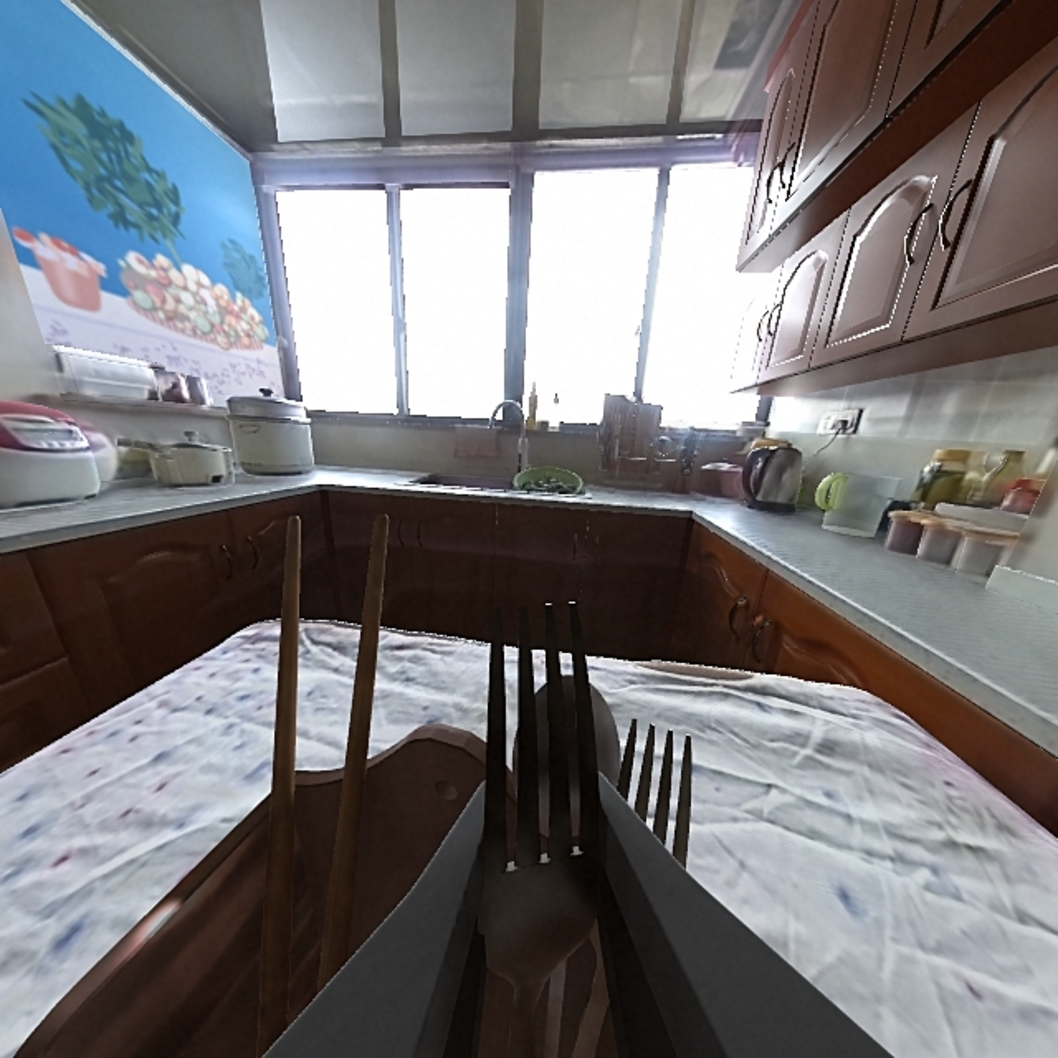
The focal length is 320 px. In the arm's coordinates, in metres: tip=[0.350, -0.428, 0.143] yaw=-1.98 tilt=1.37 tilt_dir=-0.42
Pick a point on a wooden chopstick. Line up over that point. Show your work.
Wooden chopstick: at (275, 1024)
Going straight down, the gripper lands: below the picture
Error right in the picture ≈ -0.079 m
Error up in the picture ≈ 0.002 m
Picture right, in the arm's axes = (cos(yaw), sin(yaw)) = (cos(-1.98), sin(-1.98)) = (-0.398, -0.917)
Picture up, in the arm's axes = (-sin(yaw), cos(yaw)) = (0.917, -0.398)
Move = error right * picture right + error up * picture up = -0.079 * (-0.398, -0.917) + 0.002 * (0.917, -0.398) = (0.033, 0.072) m
Goal = tip + move = (0.350, -0.428) + (0.033, 0.072) = (0.383, -0.356) m
Length of the move = sqrt(0.033^2 + 0.072^2) = 0.079 m
Lined up already (within 0.02 m)? 0.079 >= 0.02, so no
